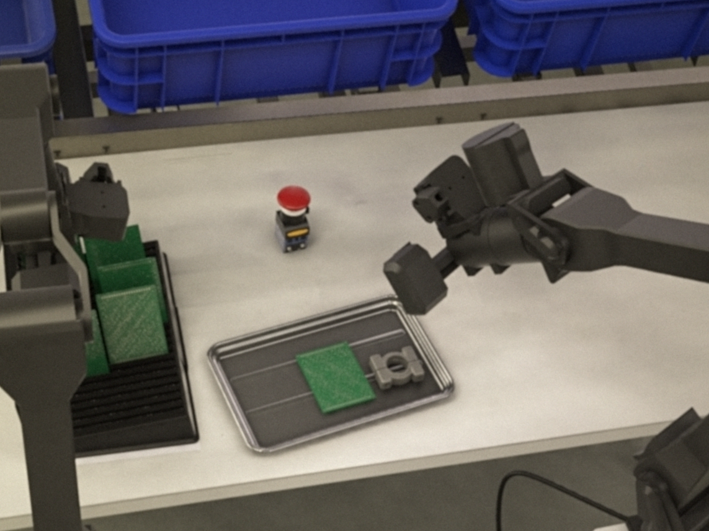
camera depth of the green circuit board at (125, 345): 1.54 meters
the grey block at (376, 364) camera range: 1.59 meters
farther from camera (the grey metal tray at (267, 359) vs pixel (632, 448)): Pixel (632, 448)
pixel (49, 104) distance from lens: 1.26 meters
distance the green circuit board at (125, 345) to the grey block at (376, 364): 0.26 meters
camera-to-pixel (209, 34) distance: 1.68 meters
